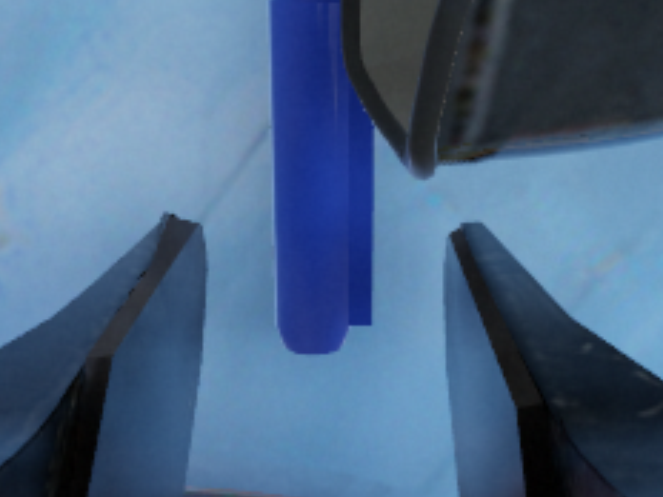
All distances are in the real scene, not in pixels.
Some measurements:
**Question:** How far is the spot at 452,135 located from the spot at 558,92? Reply in plain English.
**Answer:** distance from the spot at 452,135 to the spot at 558,92 is roughly 11 mm

**Question:** Say how far the spot at 450,355 is from the spot at 458,367. Reply in plain English.
**Answer:** The real-world distance between the spot at 450,355 and the spot at 458,367 is approximately 8 mm.

**Question:** I'm trying to figure out how much farther back the spot at 450,355 is than the spot at 452,135. Any idea? Reply in plain English.
**Answer:** The range offset of the spot at 450,355 beyond the spot at 452,135 is 36 mm.

**Question:** Checking: how far is the spot at 164,455 from my camera right now? Reply in plain English.
**Answer:** From the viewpoint of this photo, the spot at 164,455 is 123 mm away.

**Question:** Depth estimate for the spot at 558,92, please. Reply in plain English.
**Answer:** The distance from the camera to the spot at 558,92 is 103 mm.

**Question:** Tell me how far it is between the spot at 164,455 and the spot at 538,478. Reply in plain English.
**Answer:** The distance separating the spot at 164,455 and the spot at 538,478 is roughly 51 mm.

**Question:** How far does the spot at 458,367 lie from the point of view of this shot? Reply in plain English.
**Answer:** Looking through the camera, the spot at 458,367 is about 134 mm away.

